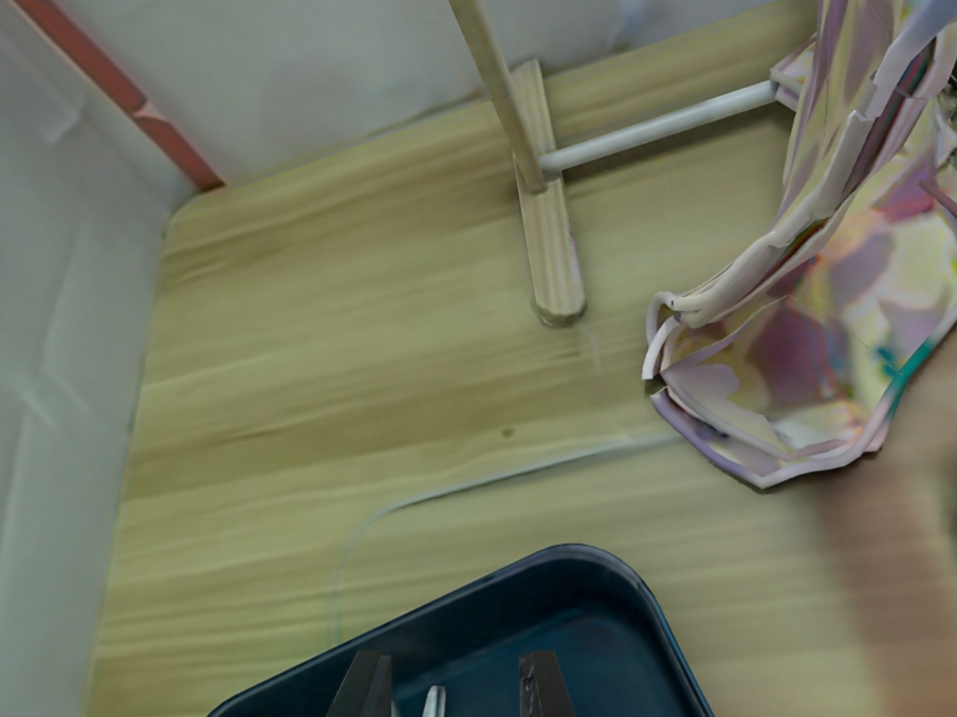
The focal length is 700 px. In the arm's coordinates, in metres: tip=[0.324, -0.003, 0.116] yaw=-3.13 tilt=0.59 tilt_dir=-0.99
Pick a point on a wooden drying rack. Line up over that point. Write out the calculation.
Wooden drying rack: pixel (556, 267)
Going straight down, the gripper lands at: (582, 713)
Offset right in the picture ≈ 0.003 m
Offset up in the picture ≈ 0.249 m
Picture right, in the arm's axes = (cos(yaw), sin(yaw)) = (cos(-3.13), sin(-3.13)) = (-1.000, -0.012)
Picture up, in the arm's axes = (-sin(yaw), cos(yaw)) = (0.012, -1.000)
Move = offset right × picture right + offset up × picture up = 0.003 × (-1.000, -0.012) + 0.249 × (0.012, -1.000) = (0.000, -0.249) m
New position = tip + move = (0.324, -0.003) + (0.000, -0.249) = (0.324, -0.252) m
Length of the move = √(0.000² + (-0.249)²) = 0.249 m
Lined up already (within 0.02 m)? 0.249 ≥ 0.02, so no
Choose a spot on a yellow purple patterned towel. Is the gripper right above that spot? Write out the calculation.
Yellow purple patterned towel: pixel (835, 258)
Going straight down, the gripper lands at: (582, 713)
Offset right in the picture ≈ 0.154 m
Offset up in the picture ≈ 0.217 m
Picture right, in the arm's axes = (cos(yaw), sin(yaw)) = (cos(-3.13), sin(-3.13)) = (-1.000, -0.012)
Picture up, in the arm's axes = (-sin(yaw), cos(yaw)) = (0.012, -1.000)
Move = offset right × picture right + offset up × picture up = 0.154 × (-1.000, -0.012) + 0.217 × (0.012, -1.000) = (-0.151, -0.219) m
New position = tip + move = (0.324, -0.003) + (-0.151, -0.219) = (0.173, -0.222) m
Length of the move = √((-0.151)² + (-0.219)²) = 0.266 m
Lined up (within 0.02 m)? 0.266 ≥ 0.02, so no
